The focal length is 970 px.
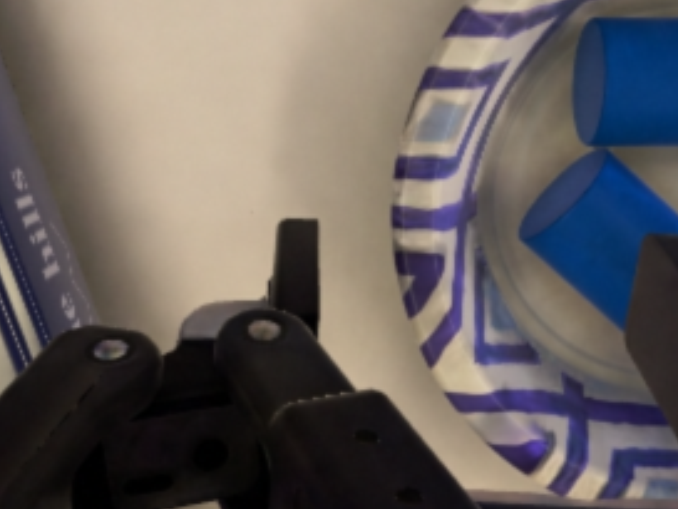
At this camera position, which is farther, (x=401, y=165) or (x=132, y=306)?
(x=132, y=306)

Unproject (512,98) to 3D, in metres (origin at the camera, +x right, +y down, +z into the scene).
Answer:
(0.042, -0.038, 0.239)

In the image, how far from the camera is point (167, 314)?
0.254m

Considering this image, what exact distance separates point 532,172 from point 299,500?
16.6 cm

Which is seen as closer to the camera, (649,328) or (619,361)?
(649,328)

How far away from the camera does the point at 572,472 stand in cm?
22.4

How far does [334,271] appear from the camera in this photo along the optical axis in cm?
25.3

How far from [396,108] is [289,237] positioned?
103 mm

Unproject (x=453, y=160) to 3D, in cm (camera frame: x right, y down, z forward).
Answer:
(2.5, -2.1, 21.6)

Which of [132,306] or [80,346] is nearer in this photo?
[80,346]

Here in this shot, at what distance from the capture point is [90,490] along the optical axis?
0.116 m

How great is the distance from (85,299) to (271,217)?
2.05 inches

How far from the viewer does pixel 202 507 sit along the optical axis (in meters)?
0.264

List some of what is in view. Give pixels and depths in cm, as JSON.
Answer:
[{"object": "blue block", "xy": [656, 75], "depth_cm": 21.4}]

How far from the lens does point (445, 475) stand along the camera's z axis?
88 millimetres

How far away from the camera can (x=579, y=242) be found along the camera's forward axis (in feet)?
0.728

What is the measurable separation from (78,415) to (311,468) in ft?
0.090

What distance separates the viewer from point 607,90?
0.214m
